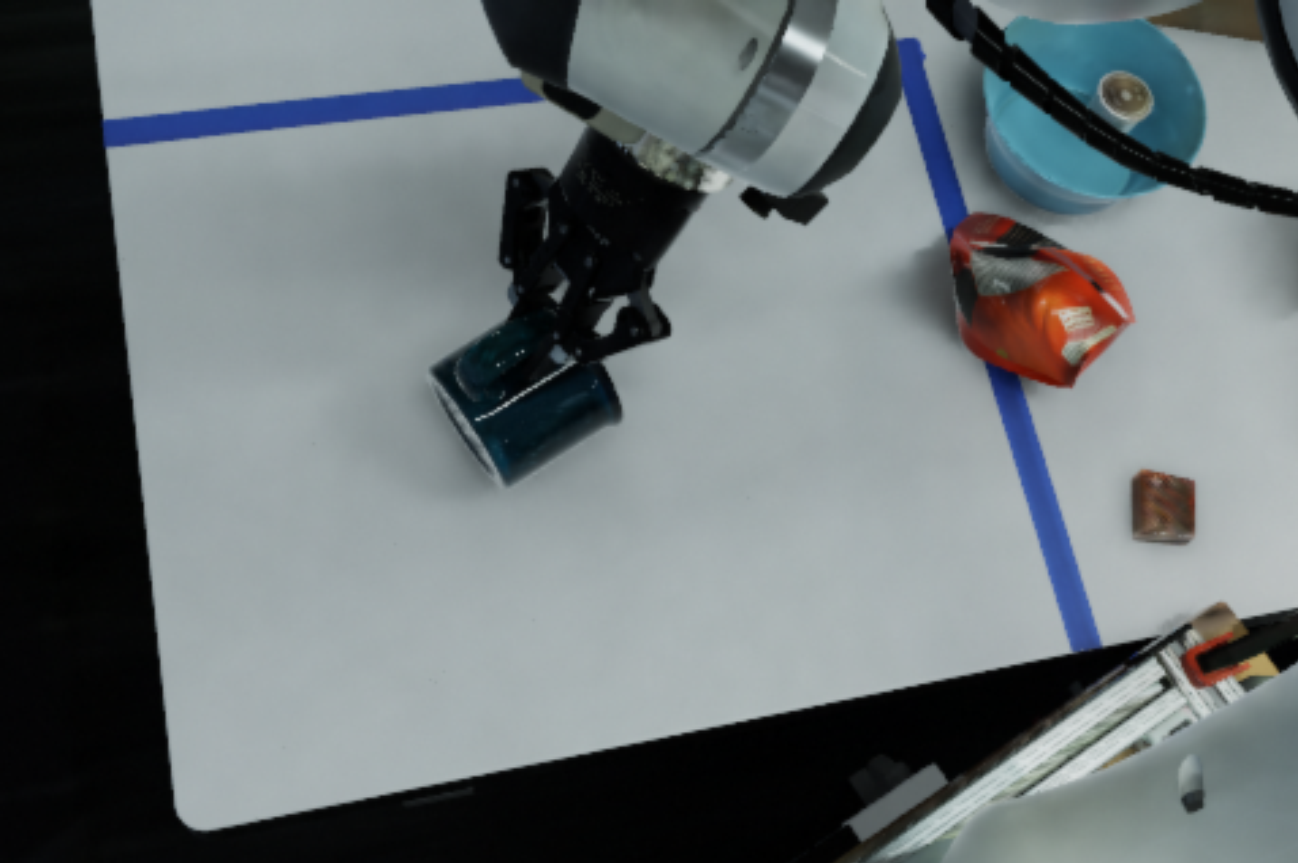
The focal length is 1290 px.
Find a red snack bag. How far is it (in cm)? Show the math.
Location: (1011, 289)
Edge pixels: (950, 267), (1112, 344)
Apparent span = sqrt((1112 - 950)^2 + (344 - 267)^2) = 179 px
Actual span ≈ 13.0 cm
Distance = focal length * actual span / apparent span = 1290 * 13.0 / 179 = 93.7 cm
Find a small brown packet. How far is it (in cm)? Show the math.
Location: (1166, 506)
Edge pixels: (1162, 472), (1162, 542)
Apparent span = 542 - 472 = 70 px
Actual span ≈ 5.3 cm
Distance = focal length * actual span / apparent span = 1290 * 5.3 / 70 = 97.7 cm
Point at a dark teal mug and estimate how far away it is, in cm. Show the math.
Location: (484, 373)
Edge pixels: (488, 328), (563, 455)
Apparent span = sqrt((563 - 488)^2 + (455 - 328)^2) = 147 px
Actual span ≈ 9.4 cm
Distance = focal length * actual span / apparent span = 1290 * 9.4 / 147 = 82.5 cm
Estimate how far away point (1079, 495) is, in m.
0.95
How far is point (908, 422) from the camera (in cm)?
94.8
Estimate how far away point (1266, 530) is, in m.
0.96
